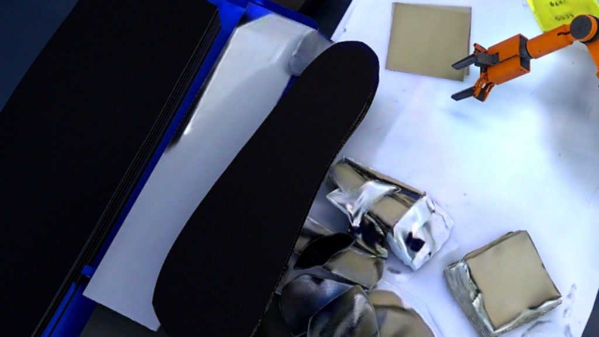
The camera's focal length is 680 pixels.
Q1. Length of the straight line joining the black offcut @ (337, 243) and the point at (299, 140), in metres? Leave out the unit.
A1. 0.24

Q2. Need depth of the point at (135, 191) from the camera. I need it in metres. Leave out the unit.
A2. 1.62

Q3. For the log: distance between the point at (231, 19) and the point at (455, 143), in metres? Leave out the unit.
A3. 0.65

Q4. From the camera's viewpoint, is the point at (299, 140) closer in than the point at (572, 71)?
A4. Yes.

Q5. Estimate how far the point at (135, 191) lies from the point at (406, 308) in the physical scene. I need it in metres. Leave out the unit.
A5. 0.69

